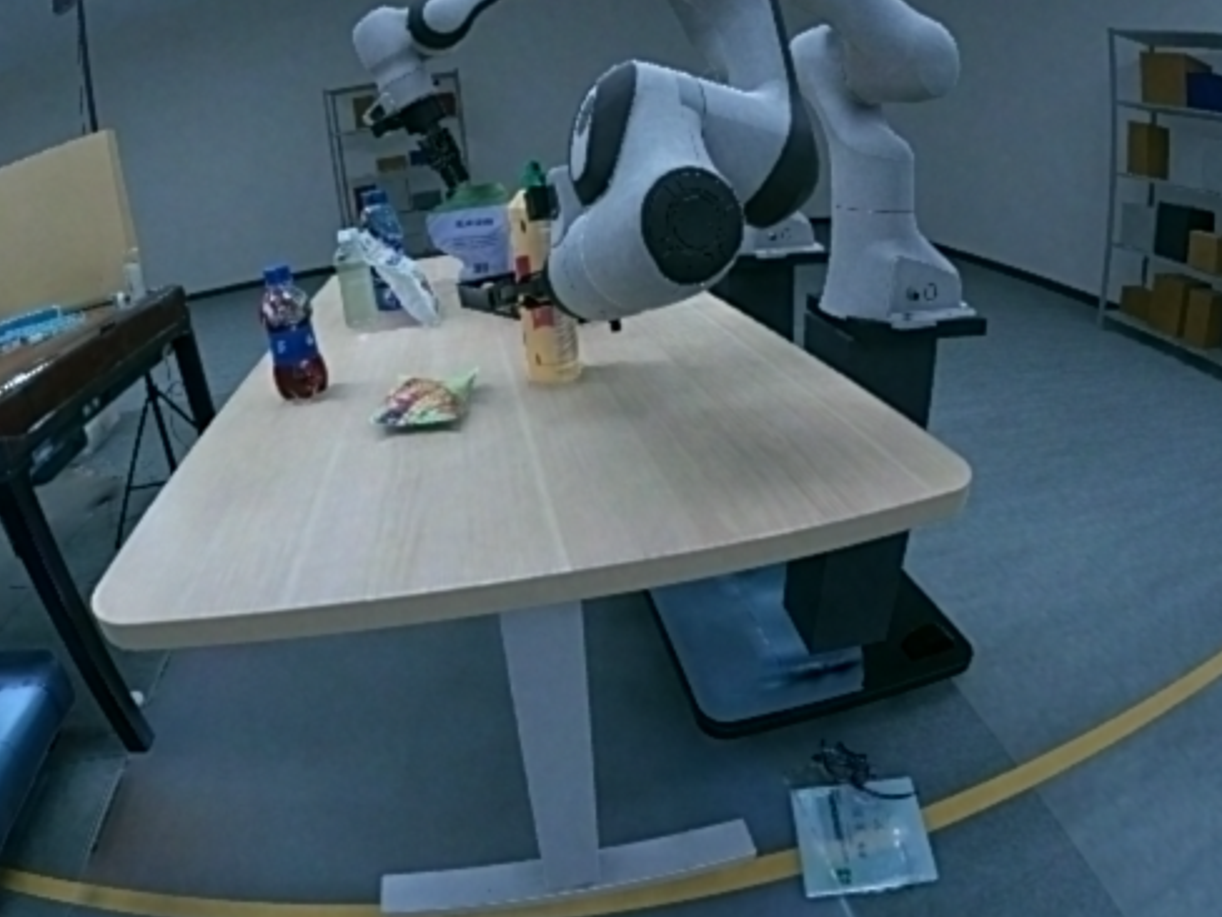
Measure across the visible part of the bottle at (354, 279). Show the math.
Physical size: about 13.9 cm
Edge pixels: (346, 240), (364, 328)
Size in the image = sqrt((364 - 346)^2 + (328 - 240)^2) = 90 px
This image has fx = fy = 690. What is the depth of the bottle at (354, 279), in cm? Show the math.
Distance = focal length * physical size / size in the image = 690 * 13.9 / 90 = 106.6 cm
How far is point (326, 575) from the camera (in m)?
0.44
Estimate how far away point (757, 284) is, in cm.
125.0
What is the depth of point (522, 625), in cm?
65.4
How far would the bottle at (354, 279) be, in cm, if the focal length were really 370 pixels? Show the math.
Distance = focal length * physical size / size in the image = 370 * 13.9 / 90 = 57.1 cm
